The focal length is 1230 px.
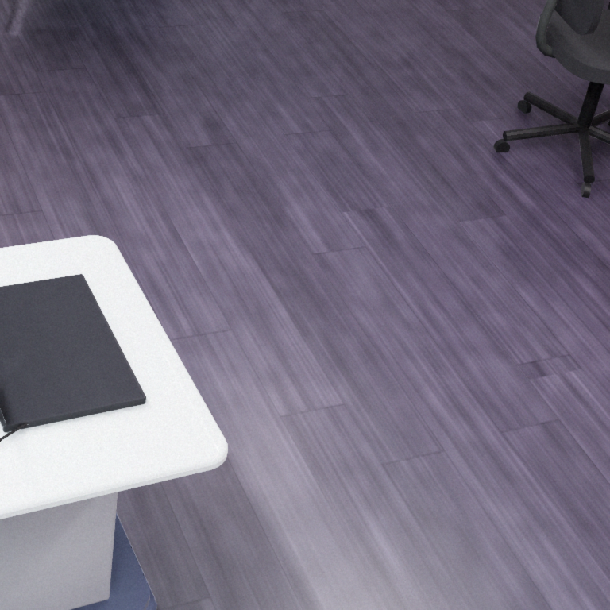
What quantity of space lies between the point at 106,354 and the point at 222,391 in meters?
1.096

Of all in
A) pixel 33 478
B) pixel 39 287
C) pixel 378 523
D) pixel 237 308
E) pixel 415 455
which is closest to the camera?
pixel 33 478

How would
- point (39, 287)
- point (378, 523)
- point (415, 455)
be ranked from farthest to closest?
point (415, 455) > point (378, 523) > point (39, 287)

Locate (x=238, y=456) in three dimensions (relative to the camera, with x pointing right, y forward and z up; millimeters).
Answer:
(-171, 3189, -391)

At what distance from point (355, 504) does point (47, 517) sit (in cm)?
96.5

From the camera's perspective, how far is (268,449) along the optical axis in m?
3.224

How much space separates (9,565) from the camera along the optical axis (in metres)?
2.422

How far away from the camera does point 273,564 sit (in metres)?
2.927

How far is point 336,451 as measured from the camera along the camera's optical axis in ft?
10.670

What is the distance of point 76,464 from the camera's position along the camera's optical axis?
6.880ft

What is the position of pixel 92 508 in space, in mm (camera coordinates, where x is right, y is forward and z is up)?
(-417, 2425, -400)

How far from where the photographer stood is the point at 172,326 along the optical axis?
3.560m

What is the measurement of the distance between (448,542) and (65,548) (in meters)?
1.027

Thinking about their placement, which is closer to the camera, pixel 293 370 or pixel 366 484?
pixel 366 484

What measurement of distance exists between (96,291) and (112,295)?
3.3 cm

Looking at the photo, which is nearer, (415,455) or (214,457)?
(214,457)

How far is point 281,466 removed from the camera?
3.181 meters

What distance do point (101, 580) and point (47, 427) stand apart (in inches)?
21.92

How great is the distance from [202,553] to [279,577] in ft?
0.636

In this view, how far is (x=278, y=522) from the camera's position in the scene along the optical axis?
303.2 cm

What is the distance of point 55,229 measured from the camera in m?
3.847

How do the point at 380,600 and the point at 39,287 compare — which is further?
the point at 380,600

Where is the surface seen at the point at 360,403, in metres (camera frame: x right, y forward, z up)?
(0.153, 3.413, -0.271)
